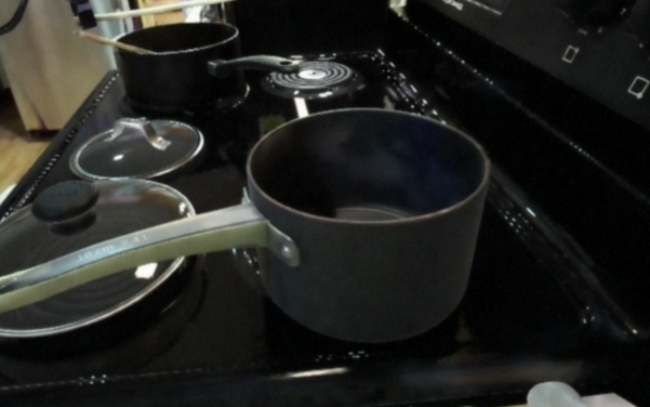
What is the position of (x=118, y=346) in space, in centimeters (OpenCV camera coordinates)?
(-16.1, 10.9, 35.2)

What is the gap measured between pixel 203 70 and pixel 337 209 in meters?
0.355

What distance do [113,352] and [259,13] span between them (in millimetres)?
782

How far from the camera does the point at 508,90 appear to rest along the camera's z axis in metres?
0.530

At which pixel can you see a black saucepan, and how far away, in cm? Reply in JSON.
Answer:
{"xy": [211, 64], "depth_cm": 67.0}

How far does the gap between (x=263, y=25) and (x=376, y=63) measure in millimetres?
259

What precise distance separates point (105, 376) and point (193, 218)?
0.137 m

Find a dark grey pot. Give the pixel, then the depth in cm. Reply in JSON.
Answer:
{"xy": [316, 223], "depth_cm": 28.7}

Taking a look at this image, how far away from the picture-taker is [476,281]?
1.361ft

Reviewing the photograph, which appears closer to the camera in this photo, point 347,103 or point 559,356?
point 559,356

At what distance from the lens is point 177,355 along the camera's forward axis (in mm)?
347

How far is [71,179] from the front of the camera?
1.819ft

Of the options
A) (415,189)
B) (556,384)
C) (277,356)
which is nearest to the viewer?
(556,384)

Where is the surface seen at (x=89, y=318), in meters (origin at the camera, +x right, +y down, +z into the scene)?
(-0.173, 0.083, 0.329)

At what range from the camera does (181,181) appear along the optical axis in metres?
0.550

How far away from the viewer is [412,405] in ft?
1.187

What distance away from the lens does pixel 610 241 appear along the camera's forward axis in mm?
392

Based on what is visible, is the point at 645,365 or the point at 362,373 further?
the point at 645,365

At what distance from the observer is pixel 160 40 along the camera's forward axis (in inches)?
31.86

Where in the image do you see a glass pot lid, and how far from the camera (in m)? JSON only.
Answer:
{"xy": [155, 142], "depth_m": 0.583}
